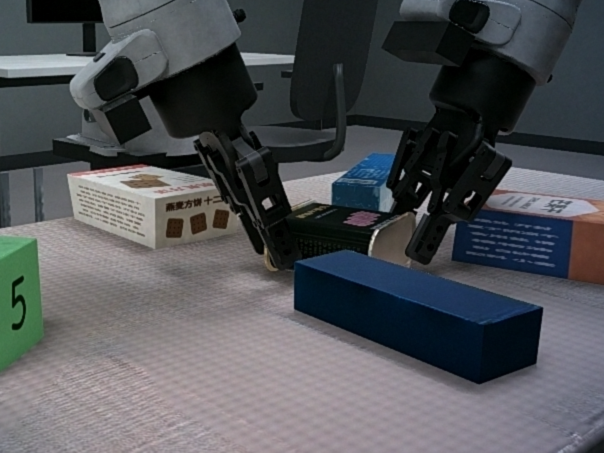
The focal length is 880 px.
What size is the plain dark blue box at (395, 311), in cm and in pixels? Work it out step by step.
Real span ≈ 16.8 cm
Endpoints: (294, 282), (537, 353)
Apparent span = √((537 - 294)² + (353 - 282)²) = 253 px
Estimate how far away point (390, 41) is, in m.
0.73
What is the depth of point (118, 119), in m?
0.60
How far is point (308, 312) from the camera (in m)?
0.61
